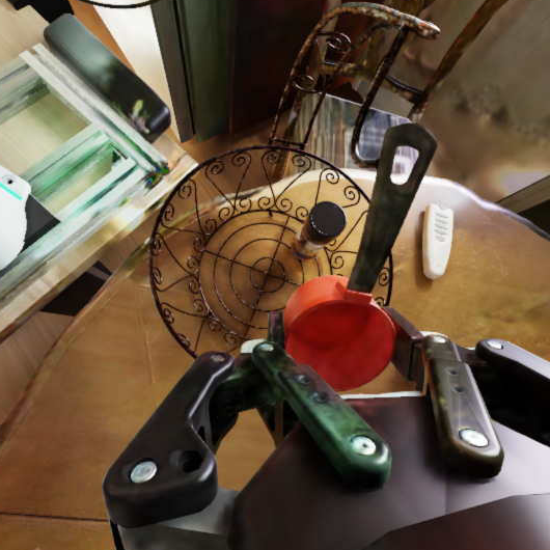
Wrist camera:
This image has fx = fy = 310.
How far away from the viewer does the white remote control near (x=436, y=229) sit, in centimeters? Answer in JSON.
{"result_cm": 53.2}
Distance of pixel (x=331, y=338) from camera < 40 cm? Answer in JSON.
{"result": true}
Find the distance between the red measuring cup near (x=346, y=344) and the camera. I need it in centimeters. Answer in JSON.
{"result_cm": 18.2}
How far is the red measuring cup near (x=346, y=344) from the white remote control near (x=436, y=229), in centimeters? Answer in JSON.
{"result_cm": 43.9}
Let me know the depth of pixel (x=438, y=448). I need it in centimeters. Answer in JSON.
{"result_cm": 7.3}
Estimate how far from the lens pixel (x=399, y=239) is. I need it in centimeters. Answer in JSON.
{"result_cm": 54.4}
